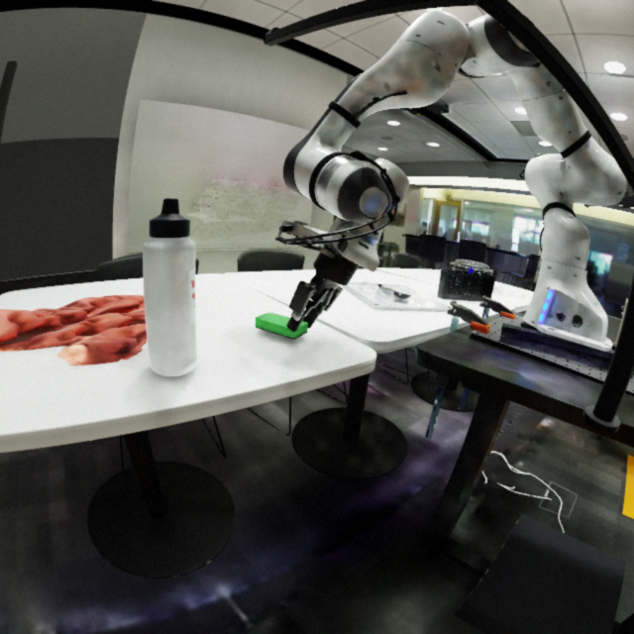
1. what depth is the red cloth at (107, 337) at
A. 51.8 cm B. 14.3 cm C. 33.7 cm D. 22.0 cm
A
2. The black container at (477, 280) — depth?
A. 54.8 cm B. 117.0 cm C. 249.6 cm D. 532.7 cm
B
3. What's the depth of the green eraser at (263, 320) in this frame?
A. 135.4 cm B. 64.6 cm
B
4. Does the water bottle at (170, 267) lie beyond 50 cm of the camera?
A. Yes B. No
B
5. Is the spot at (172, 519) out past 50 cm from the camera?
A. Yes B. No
A
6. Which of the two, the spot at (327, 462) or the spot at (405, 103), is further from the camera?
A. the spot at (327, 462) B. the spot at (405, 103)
A
